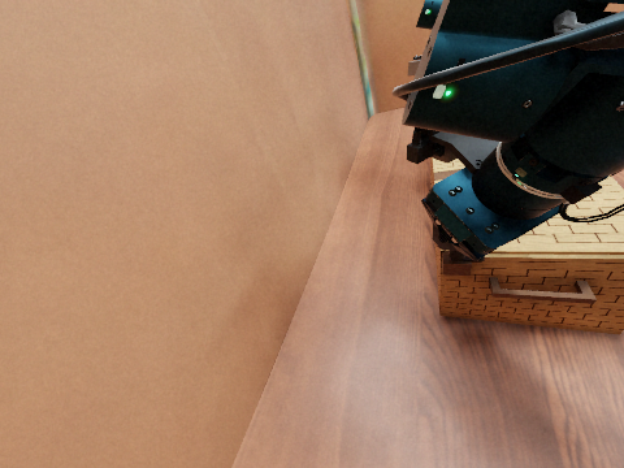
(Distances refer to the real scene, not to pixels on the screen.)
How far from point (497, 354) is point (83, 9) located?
605 millimetres

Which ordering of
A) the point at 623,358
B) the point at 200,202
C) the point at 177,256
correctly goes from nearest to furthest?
1. the point at 177,256
2. the point at 200,202
3. the point at 623,358

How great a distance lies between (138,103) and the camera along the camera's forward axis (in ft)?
0.833

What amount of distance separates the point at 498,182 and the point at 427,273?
324 mm

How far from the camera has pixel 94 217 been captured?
0.214 metres

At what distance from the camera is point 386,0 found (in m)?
0.916

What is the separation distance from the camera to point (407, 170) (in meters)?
0.765

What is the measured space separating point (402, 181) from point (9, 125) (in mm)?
735

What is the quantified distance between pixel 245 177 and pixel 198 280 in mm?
175

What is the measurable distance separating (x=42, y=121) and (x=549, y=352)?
0.597 metres

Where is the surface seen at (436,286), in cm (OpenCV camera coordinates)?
(20.5, 9.1, 47.1)

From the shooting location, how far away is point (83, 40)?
0.213 meters

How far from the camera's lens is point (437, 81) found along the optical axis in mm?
111

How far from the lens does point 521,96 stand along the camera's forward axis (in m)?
0.135

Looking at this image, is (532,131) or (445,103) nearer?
(445,103)

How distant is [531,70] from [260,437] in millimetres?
465

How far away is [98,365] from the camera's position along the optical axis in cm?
21.2

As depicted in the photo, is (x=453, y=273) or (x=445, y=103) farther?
(x=453, y=273)

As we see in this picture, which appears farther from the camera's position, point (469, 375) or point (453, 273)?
point (469, 375)

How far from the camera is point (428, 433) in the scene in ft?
1.074

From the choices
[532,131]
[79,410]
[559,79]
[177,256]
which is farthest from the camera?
[177,256]

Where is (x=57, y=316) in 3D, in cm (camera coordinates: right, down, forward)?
(-21.3, 6.9, 18.9)

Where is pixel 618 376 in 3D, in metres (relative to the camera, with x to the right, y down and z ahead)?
(0.336, 0.160, 0.333)
